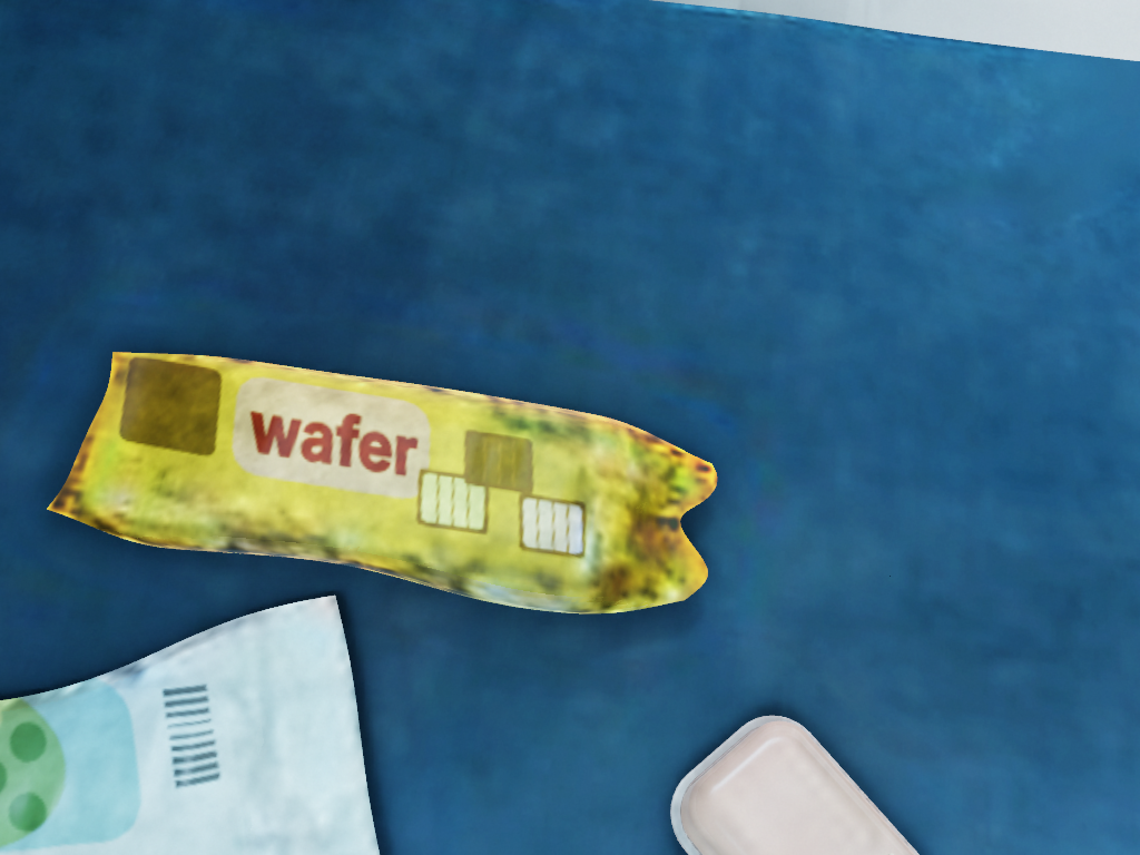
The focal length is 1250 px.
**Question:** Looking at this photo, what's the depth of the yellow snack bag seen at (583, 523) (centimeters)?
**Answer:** about 38.6 centimetres

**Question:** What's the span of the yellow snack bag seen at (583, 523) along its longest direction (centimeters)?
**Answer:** about 20.1 centimetres

